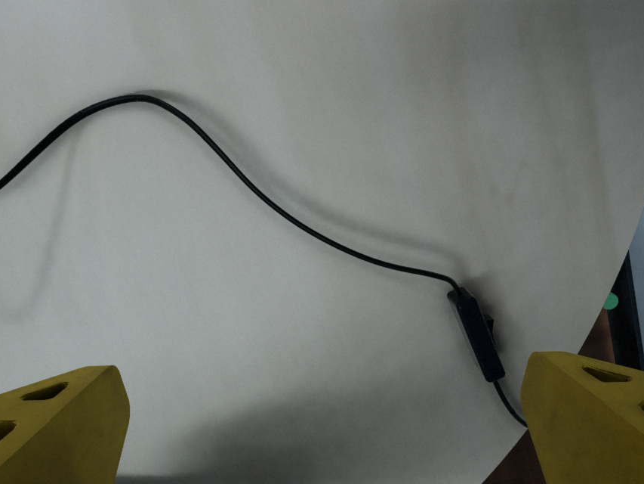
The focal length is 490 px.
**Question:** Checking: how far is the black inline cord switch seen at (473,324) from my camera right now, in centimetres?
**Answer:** 30.6 centimetres

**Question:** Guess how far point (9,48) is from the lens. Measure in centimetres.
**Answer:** 28.4 centimetres

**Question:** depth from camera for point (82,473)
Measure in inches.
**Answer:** 3.1 inches

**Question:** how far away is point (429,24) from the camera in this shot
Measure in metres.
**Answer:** 0.289 metres

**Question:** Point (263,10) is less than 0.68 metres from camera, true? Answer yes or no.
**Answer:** yes

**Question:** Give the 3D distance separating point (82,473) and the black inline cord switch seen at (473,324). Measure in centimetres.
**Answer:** 26.4 centimetres

